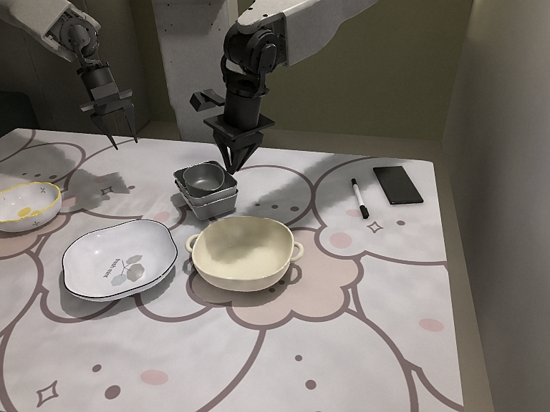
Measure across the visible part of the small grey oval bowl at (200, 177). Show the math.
Real size ≈ 8.3 cm
Edges: (185, 185), (224, 172)
Size in pixels = √((224 - 185)² + (185 - 172)²) = 41 px
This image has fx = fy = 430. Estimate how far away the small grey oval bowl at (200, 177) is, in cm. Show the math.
Distance from the camera = focal length · real size / size in pixels = 430 · 8.3 / 41 = 87.0 cm
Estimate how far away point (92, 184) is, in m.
1.005
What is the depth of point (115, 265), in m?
0.763
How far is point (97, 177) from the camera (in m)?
1.031
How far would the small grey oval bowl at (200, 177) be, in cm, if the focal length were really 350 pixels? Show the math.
Distance from the camera = focal length · real size / size in pixels = 350 · 8.3 / 41 = 70.9 cm
